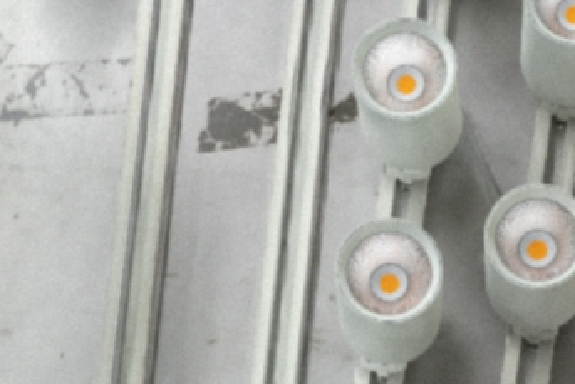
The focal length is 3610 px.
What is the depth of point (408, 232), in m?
2.540
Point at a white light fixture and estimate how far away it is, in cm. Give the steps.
Location: (424, 123)
Edge pixels: (358, 113), (459, 93)
Size in the image = √((459 - 358)² + (113 - 93)²) = 103 px
Real size ≈ 7.7 cm
Distance from the camera = focal length · real size / size in the image = 3610 · 7.7 / 103 = 269.9 cm
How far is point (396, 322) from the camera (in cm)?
251.6
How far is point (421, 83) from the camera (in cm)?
262.5
